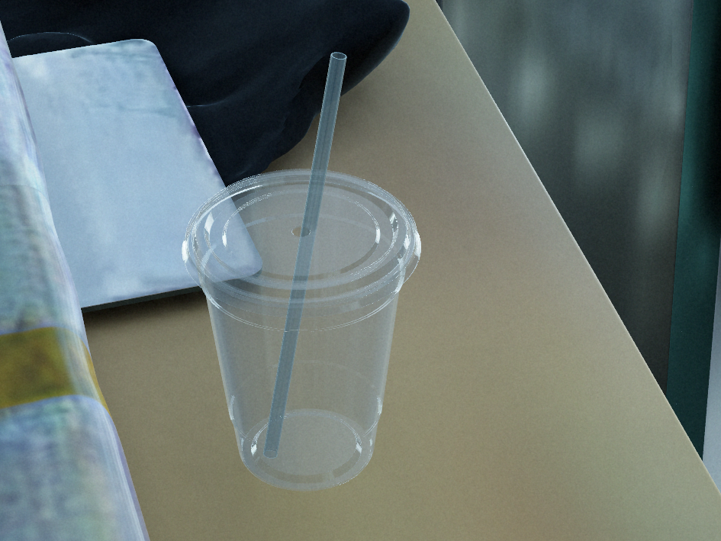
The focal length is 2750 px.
Measured from the camera, the drinking straw @ (317, 165) is 1.1 meters away.
The depth at the spot at (568, 232) is 1.3 meters.
The depth of the spot at (501, 348) is 1.2 meters.
Looking through the camera, the spot at (229, 526) is about 1.1 meters away.
Along the camera's viewing axis, the spot at (177, 134) is 1.3 meters out.
In this image, the depth of the spot at (570, 378) is roughly 1.2 meters.
The 3D distance between the spot at (570, 378) and the spot at (568, 232) comes to 0.1 meters.
